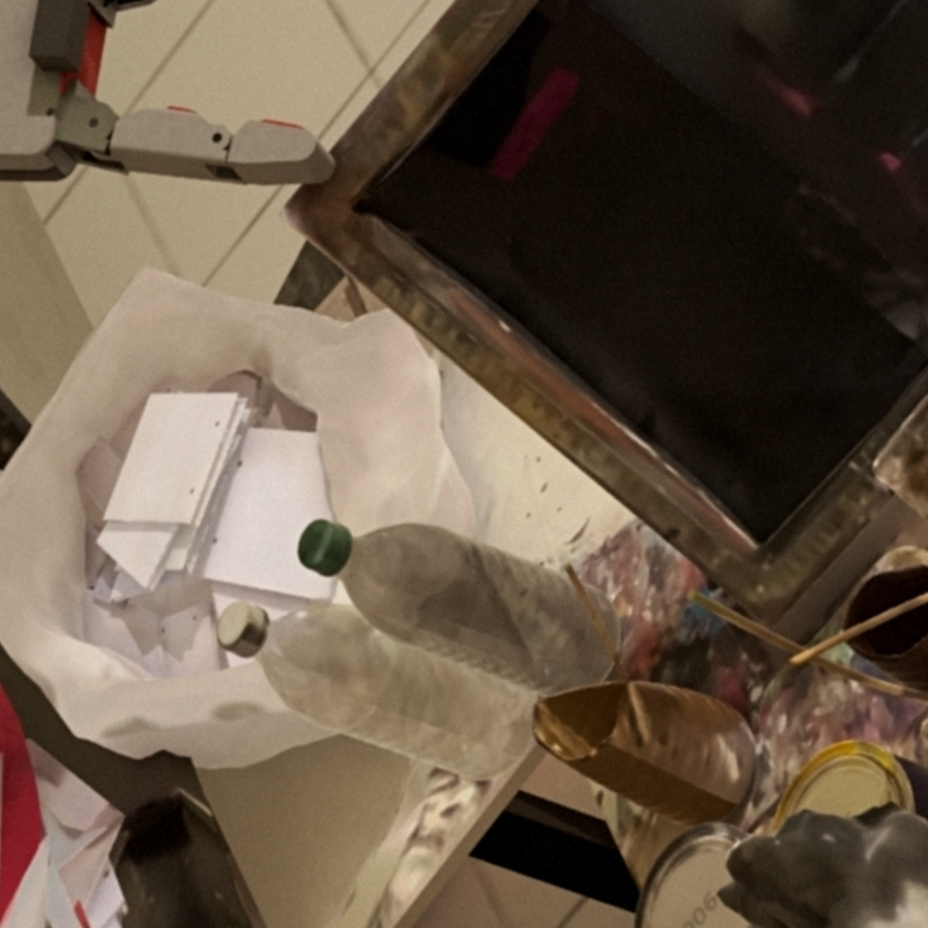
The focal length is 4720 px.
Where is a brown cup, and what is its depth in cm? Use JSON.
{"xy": [645, 745], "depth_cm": 263.9}
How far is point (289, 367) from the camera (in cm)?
304.8
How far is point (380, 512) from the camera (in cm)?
288.4
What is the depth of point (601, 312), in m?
2.666
